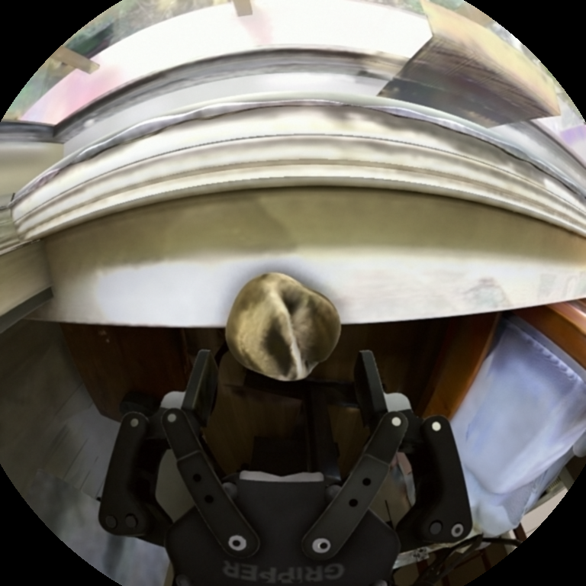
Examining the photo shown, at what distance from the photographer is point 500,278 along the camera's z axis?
133 mm

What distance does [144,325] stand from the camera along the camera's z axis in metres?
0.145

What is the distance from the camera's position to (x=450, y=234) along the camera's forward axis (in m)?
0.122

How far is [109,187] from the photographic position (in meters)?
0.066

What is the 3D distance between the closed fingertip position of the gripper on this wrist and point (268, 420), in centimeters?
123.3

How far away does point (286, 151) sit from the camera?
0.213 feet

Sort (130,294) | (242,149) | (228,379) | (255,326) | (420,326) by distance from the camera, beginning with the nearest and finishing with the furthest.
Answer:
(242,149) < (255,326) < (130,294) < (420,326) < (228,379)

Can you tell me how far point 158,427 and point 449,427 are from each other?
0.127 metres

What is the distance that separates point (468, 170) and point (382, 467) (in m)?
0.115

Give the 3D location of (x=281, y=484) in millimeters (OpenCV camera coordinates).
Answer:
(-4, 67, 63)

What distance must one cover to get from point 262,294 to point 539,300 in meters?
0.266

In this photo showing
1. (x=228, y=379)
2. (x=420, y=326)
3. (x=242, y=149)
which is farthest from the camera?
(x=228, y=379)

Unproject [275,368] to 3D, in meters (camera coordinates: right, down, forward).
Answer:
(-0.009, 0.040, 0.118)

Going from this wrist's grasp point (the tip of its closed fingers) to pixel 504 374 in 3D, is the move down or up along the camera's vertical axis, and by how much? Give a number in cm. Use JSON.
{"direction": "down", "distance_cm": 12.1}

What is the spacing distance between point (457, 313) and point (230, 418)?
1.319m

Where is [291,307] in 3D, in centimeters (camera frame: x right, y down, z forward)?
(-0.1, 0.7, 11.5)

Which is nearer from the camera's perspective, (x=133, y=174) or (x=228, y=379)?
(x=133, y=174)

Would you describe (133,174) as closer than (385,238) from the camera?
Yes

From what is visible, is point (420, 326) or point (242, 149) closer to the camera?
point (242, 149)

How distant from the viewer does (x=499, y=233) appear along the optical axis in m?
0.120

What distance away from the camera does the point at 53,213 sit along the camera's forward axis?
67 mm

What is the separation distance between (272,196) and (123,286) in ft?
0.385

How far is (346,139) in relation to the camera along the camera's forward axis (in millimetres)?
63

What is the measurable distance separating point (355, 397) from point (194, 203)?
3.505 feet

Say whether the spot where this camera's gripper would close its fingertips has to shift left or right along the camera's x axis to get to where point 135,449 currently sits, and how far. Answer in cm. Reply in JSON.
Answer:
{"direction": "left", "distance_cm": 6.1}

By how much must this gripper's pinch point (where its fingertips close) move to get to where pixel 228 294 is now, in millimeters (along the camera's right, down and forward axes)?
(-35, -30, 4)

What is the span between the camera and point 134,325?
0.477 ft
